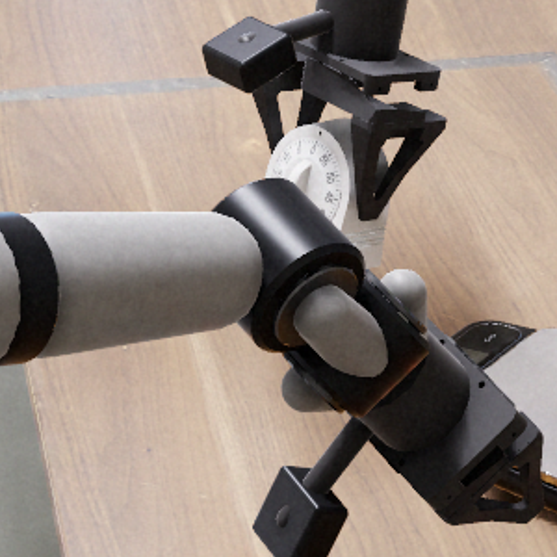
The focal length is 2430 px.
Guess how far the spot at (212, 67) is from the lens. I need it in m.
1.48
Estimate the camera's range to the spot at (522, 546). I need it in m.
1.42
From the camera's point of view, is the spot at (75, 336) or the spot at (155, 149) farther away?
spot at (155, 149)
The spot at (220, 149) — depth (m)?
1.83
